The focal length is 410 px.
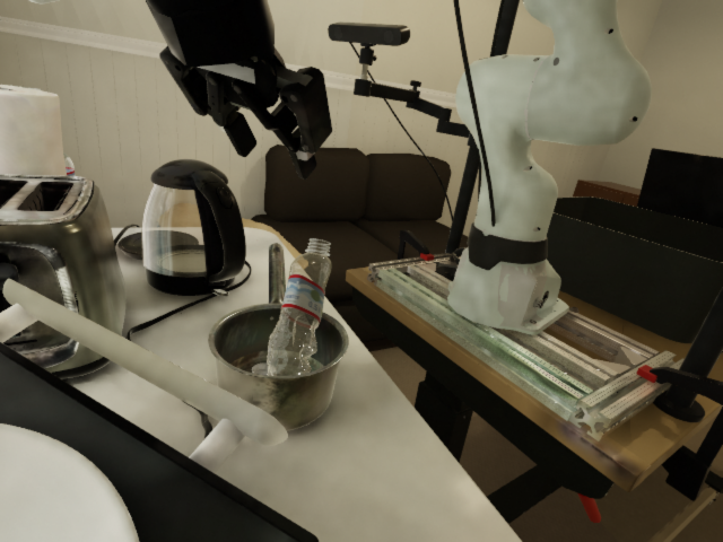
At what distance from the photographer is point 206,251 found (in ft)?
2.141

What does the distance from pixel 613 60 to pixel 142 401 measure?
66.7 cm

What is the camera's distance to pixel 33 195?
500 millimetres

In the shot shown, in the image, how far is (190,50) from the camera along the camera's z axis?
0.258m

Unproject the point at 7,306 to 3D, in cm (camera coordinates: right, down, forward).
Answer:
(-35.7, 3.6, 41.2)

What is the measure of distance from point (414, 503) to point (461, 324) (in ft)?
1.052

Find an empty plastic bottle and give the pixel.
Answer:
(301, 317)

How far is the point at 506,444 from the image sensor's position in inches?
59.09

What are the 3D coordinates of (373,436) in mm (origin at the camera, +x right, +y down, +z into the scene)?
(13, 182, 449)

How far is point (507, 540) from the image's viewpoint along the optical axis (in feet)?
1.177

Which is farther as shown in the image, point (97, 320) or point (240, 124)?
point (97, 320)

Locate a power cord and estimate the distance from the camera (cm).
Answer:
(167, 315), 60.8 cm

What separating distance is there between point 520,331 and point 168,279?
1.853ft

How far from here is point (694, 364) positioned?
0.538 meters

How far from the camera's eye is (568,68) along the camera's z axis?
0.499m

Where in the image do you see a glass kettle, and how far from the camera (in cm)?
(174,232), 63.4 cm

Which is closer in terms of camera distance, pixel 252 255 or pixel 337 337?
pixel 337 337

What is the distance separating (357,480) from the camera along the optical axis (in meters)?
0.394

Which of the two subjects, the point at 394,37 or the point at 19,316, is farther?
the point at 394,37

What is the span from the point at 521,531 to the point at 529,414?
0.879 metres
